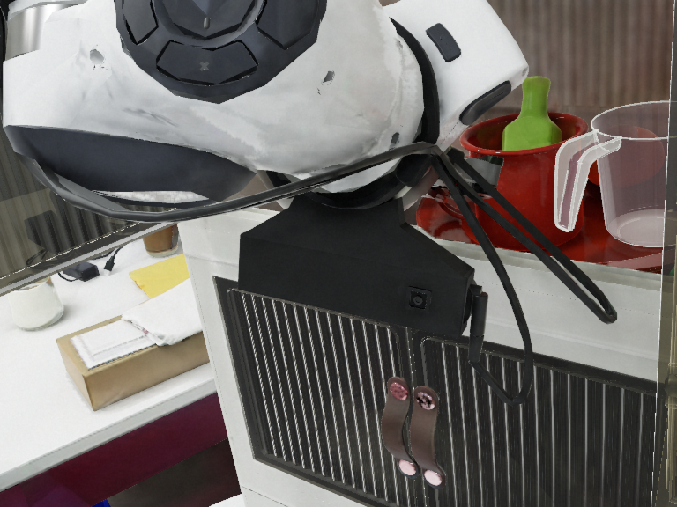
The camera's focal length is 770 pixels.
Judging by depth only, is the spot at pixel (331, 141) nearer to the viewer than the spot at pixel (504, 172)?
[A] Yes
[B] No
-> A
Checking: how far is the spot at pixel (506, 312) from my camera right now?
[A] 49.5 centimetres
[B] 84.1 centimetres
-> A
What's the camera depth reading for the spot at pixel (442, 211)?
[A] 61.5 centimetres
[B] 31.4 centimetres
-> A
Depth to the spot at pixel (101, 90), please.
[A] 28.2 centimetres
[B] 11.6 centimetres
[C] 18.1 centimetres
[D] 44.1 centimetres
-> A
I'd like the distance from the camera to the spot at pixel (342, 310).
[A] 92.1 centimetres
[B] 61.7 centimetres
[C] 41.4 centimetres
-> C
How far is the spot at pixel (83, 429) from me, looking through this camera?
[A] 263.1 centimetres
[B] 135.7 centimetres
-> B
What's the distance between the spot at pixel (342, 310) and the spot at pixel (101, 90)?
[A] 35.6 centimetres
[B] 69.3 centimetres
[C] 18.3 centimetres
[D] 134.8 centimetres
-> C
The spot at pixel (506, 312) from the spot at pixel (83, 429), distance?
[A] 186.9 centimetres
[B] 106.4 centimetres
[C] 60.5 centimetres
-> B
